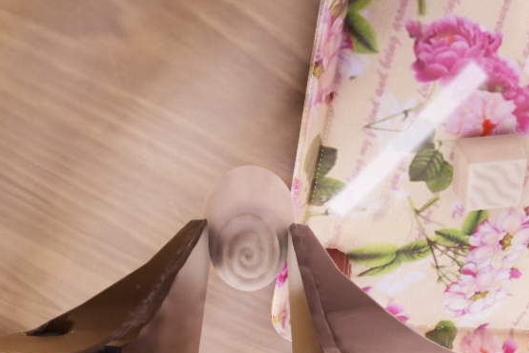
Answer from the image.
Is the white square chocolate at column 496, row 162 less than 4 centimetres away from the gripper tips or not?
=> No.
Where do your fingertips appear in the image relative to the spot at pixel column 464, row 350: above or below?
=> Above.
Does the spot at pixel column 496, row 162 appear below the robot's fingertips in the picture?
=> No.
